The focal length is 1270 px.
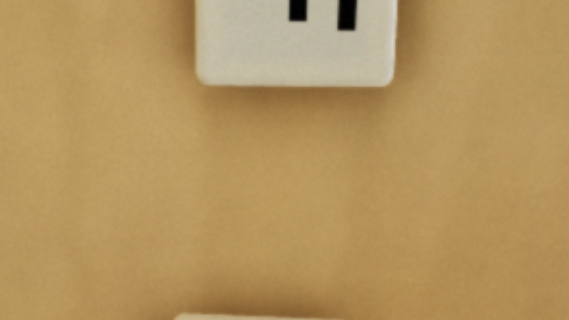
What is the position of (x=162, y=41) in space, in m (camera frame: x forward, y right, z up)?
(0.124, -0.012, 0.012)

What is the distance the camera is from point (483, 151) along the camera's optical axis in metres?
0.13

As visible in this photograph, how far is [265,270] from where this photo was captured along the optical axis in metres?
0.13

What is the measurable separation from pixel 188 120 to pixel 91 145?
1.0 cm

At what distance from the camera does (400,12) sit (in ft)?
0.40

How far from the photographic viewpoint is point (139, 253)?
0.430ft

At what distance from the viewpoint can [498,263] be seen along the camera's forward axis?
132mm

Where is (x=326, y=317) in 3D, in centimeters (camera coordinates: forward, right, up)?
(13.4, 0.4, -1.7)

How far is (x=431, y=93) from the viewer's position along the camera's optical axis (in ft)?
0.41

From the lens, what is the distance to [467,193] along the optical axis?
0.13 meters

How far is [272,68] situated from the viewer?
0.12 metres

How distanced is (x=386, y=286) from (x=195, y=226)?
0.82 inches

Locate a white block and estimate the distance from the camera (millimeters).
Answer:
[257, 8], 119 millimeters

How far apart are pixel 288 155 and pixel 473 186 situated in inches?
0.74
